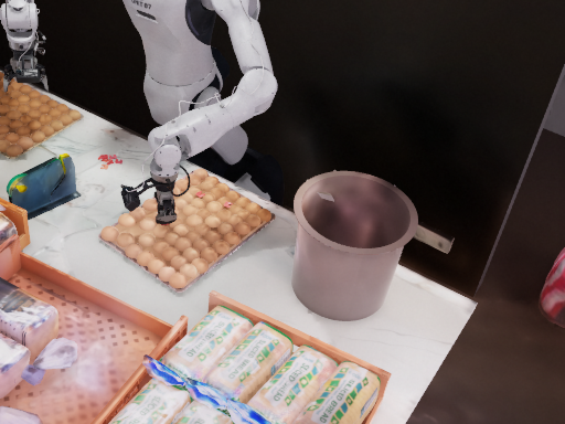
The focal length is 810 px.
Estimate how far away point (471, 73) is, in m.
2.78
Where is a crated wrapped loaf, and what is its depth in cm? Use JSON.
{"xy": [297, 372], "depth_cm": 190.6}
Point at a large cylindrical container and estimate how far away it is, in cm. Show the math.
Position in the image: (338, 253)
Endpoints: (352, 321), (357, 172)
Apparent size = √((357 - 352)² + (321 - 172)²) = 149 px
Physical size ≈ 40.7 cm
Distance = focal length × physical size / apparent size = 810 × 40.7 / 149 = 221.3 cm
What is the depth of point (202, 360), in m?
1.90
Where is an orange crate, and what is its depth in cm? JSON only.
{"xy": [343, 356], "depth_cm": 195.0}
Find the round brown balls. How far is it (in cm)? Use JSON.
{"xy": [209, 235], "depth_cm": 234.3}
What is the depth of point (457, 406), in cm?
288.2
